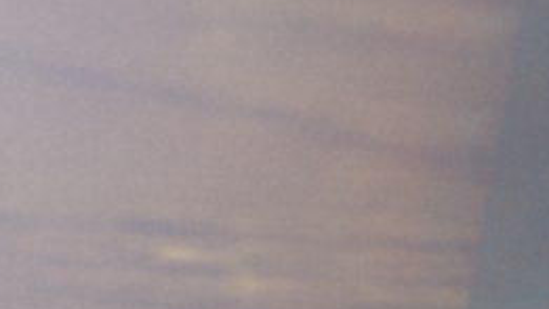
**From where this photo was taken, how far away is the spot at (398, 13), in mm? Just the number.**
182

**Compute the depth of the spot at (375, 85) in camera coordinates. (Unit: mm) Just the number.**
188

**How far away does the spot at (28, 9) sit from the point where this was shot, in mm? Just the number.**
180

**How far back from the lens is the spot at (423, 59), in mm? Just the number.**
186

